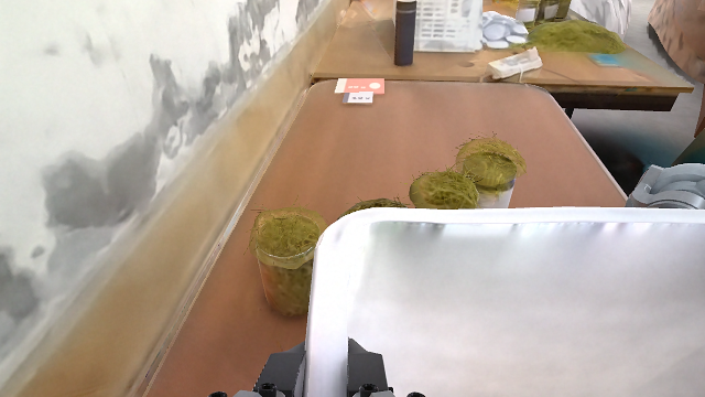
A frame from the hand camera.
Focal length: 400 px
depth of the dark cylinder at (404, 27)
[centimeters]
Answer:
129.8 cm or so.
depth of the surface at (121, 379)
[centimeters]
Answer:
47.0 cm or so.
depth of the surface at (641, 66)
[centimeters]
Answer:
133.9 cm or so.
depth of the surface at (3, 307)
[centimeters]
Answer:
32.7 cm or so.
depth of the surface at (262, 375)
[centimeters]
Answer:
12.7 cm or so.
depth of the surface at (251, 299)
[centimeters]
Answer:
55.9 cm or so.
